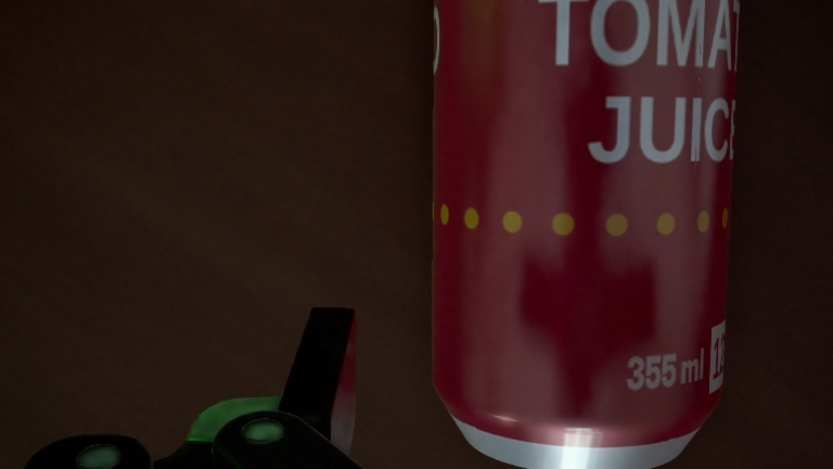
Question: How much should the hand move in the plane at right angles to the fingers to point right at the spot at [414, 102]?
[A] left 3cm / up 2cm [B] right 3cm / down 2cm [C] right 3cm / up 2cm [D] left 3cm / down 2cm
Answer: [A] left 3cm / up 2cm

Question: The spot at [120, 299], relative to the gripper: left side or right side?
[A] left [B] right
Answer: [A] left

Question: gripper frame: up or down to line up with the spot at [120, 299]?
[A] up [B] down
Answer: [B] down

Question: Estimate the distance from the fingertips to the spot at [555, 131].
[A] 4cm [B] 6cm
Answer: [A] 4cm

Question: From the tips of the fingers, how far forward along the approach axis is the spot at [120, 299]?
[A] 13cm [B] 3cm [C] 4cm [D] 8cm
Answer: [D] 8cm

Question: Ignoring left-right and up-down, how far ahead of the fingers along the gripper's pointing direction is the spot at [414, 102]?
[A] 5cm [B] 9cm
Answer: [B] 9cm

